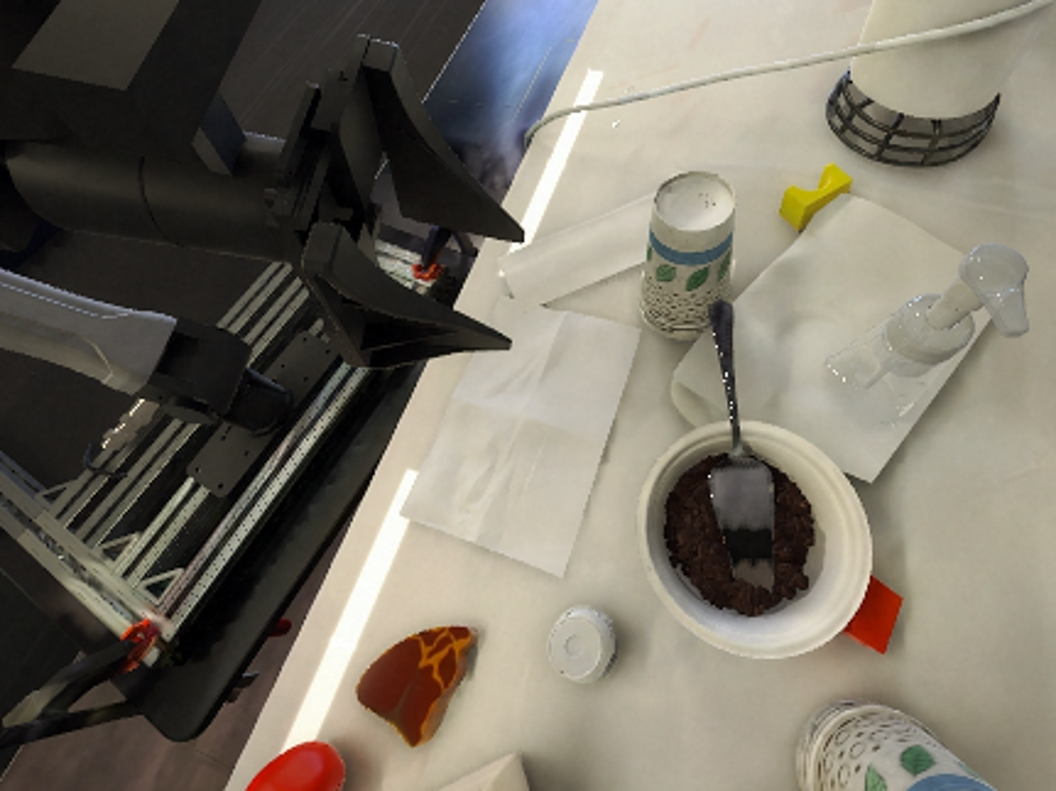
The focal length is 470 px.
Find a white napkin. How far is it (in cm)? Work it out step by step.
Position in the image: (552, 442)
Opposite edges: (480, 545), (558, 311)
Size in pixels = sqrt((558 - 480)**2 + (545 - 311)**2) = 247 px
Actual size ~ 23.3 cm
Distance from the camera = focal length * actual size / size in pixels = 470 * 23.3 / 247 = 44.3 cm
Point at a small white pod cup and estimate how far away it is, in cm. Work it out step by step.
Position in the image: (584, 642)
Opposite edges: (581, 605), (581, 683)
Size in pixels = 683 - 605 = 78 px
Actual size ~ 5.4 cm
Distance from the camera = focal length * actual size / size in pixels = 470 * 5.4 / 78 = 32.5 cm
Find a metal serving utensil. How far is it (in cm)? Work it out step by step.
Position in the image: (750, 495)
Opposite edges: (710, 303), (757, 585)
Size in pixels = sqrt((757 - 710)**2 + (585 - 303)**2) = 286 px
Actual size ~ 21.0 cm
Distance from the camera = focal length * actual size / size in pixels = 470 * 21.0 / 286 = 34.5 cm
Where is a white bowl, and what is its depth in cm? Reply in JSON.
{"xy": [819, 606], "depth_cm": 30.9}
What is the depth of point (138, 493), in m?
0.521
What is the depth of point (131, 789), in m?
1.102
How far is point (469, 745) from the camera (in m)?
0.338
